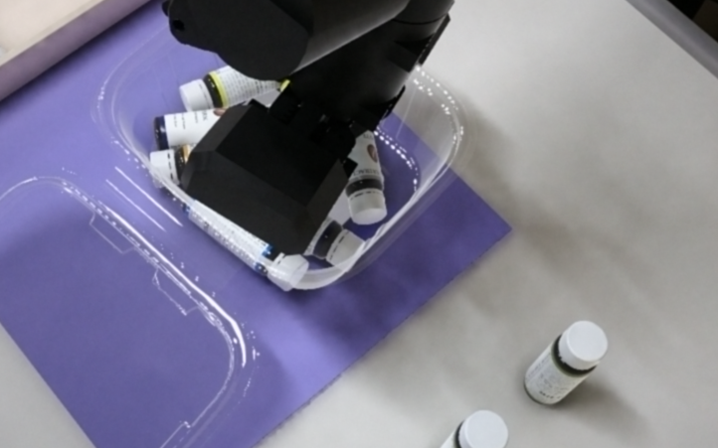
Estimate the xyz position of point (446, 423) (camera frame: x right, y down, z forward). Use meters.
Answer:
(0.047, 0.108, 0.481)

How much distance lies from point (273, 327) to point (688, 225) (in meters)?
0.263

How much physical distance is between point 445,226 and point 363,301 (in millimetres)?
69

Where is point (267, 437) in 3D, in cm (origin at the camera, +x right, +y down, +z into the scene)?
(-4.8, 11.3, 47.0)

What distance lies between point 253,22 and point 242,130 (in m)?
0.085

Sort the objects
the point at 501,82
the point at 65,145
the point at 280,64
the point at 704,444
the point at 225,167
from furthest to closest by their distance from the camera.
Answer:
the point at 501,82 > the point at 65,145 > the point at 704,444 > the point at 225,167 > the point at 280,64

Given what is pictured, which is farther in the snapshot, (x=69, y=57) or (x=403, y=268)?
(x=69, y=57)

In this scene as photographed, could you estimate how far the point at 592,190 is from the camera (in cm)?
55.1

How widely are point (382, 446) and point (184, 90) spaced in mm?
236

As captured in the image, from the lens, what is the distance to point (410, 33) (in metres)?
0.365

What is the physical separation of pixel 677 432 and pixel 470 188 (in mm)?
182

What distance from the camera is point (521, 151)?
1.835ft

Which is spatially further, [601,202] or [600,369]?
[601,202]

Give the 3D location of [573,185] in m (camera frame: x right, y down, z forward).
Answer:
(0.134, -0.024, 0.552)

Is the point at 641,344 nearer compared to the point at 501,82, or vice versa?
the point at 641,344

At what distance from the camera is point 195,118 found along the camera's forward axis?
518 millimetres

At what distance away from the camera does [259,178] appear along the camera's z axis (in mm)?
358

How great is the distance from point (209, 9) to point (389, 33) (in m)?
0.089

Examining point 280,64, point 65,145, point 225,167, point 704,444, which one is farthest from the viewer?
point 65,145

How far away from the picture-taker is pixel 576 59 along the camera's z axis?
0.594 m

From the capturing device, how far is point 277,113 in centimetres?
40.0

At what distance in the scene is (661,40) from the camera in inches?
23.92

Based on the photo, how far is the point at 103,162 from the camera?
1.737 ft
